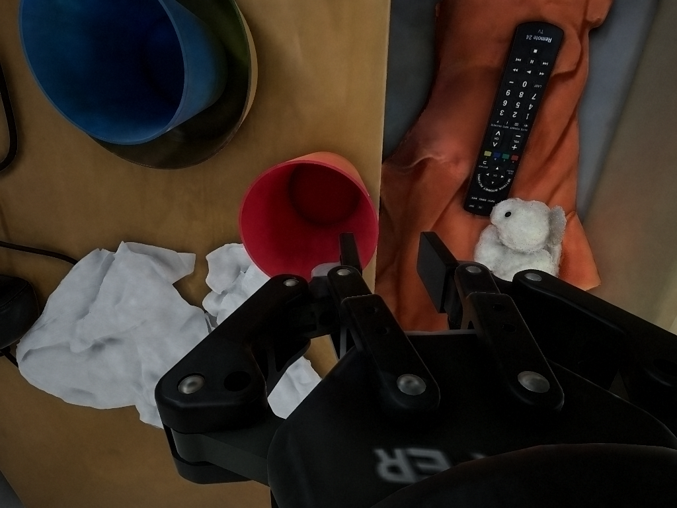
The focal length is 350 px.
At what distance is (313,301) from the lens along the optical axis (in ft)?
0.387

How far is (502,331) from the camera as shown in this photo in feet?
0.290

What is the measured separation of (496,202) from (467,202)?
3.5 centimetres

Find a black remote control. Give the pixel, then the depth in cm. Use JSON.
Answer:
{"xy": [530, 65], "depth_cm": 38.5}

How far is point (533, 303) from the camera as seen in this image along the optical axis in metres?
0.119

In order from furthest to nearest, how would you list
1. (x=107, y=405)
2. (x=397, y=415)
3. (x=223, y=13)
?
(x=107, y=405), (x=223, y=13), (x=397, y=415)

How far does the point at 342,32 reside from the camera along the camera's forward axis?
0.725 ft

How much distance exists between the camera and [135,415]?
0.400 m

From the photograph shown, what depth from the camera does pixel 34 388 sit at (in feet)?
1.292

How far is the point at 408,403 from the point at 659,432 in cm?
5.1

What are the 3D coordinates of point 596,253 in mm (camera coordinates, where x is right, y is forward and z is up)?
(337, 464, 0)

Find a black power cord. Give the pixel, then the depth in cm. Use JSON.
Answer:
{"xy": [9, 160], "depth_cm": 27.0}

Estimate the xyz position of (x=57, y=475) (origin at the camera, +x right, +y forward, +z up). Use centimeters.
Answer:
(-37.1, 46.7, -29.1)

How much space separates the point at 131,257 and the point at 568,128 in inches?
19.37

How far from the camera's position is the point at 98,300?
29.4 cm

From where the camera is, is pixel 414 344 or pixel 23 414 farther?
pixel 23 414

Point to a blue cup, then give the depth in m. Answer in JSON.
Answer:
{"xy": [80, 63], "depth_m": 0.190}

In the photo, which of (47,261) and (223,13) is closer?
(223,13)

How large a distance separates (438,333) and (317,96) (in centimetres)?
19.4

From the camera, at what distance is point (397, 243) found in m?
0.514
